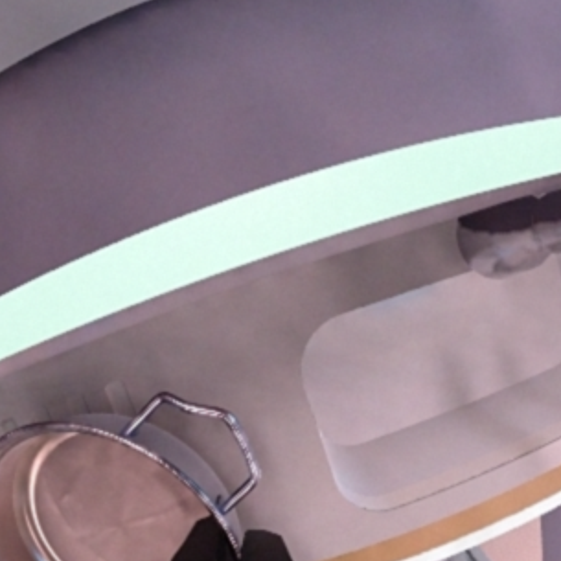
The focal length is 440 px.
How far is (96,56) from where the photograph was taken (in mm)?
684

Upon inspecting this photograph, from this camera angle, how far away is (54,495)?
0.438 ft

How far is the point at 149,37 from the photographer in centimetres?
68.6

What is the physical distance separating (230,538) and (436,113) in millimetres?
746

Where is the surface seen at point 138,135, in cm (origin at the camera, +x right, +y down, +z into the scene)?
(-22.9, -24.5, 68.3)

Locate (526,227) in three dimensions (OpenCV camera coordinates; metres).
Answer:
(0.071, -0.018, 0.115)

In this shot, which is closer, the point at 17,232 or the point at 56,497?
the point at 56,497

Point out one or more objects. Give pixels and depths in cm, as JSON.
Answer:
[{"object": "silver metal pot", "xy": [41, 503], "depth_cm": 13.4}]

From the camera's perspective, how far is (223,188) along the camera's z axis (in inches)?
26.94

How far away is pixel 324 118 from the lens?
690 millimetres

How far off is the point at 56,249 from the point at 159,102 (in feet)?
0.977

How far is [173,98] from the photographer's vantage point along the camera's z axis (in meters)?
0.685

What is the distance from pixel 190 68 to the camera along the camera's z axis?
0.687 m

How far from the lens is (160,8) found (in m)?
0.688

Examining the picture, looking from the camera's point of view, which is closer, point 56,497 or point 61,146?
point 56,497

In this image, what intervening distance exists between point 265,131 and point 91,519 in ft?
2.114

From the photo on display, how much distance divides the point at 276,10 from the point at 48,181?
49.1 centimetres
